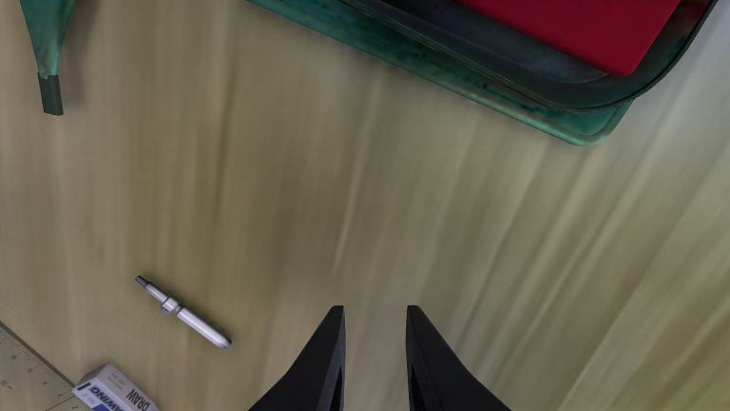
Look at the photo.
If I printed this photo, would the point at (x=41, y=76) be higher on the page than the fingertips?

Yep.

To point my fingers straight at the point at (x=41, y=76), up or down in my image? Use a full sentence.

Per the wrist feed, pointing the jaws at the point at (x=41, y=76) needs a move up.

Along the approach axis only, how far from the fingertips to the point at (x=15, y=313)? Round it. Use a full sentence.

Looking down the gripper's axis, the fingertips are behind the point at (x=15, y=313) by 6 centimeters.

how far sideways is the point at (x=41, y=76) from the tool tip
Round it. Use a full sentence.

Lining my fingers up with the point at (x=41, y=76) takes a sideways move of 11 centimeters to the left.

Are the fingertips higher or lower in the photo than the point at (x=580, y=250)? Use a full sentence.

In the photo, the fingertips appear lower than the point at (x=580, y=250).

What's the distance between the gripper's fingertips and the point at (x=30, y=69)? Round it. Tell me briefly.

The point at (x=30, y=69) sits 15 centimeters from the gripper's fingertips.

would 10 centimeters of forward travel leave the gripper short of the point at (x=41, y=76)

Nope.

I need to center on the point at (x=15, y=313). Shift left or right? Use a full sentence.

The lateral correction needed for the point at (x=15, y=313) is to the left.

